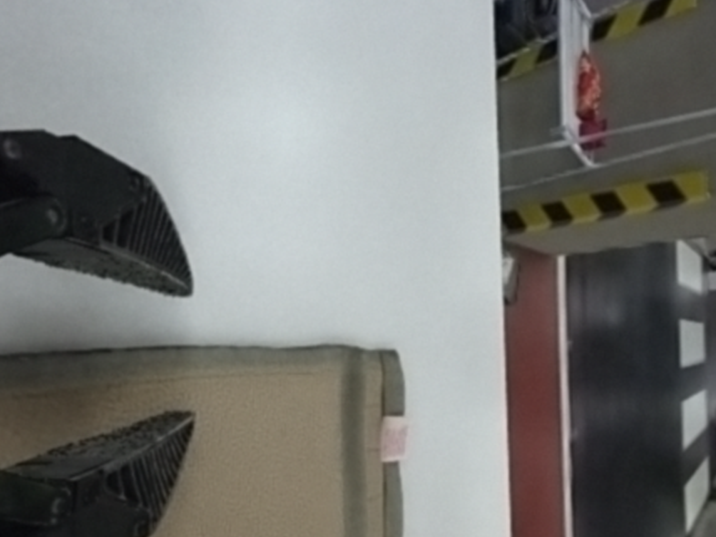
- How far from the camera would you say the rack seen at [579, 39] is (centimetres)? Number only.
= 179.9
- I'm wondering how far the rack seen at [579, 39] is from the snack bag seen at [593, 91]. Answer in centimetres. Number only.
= 20.7
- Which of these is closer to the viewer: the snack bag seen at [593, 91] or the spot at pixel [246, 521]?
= spot at pixel [246, 521]
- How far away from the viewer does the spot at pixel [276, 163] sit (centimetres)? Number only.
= 28.2
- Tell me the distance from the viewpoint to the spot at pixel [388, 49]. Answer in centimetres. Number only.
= 36.9
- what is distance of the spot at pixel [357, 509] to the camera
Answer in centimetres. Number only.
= 27.8
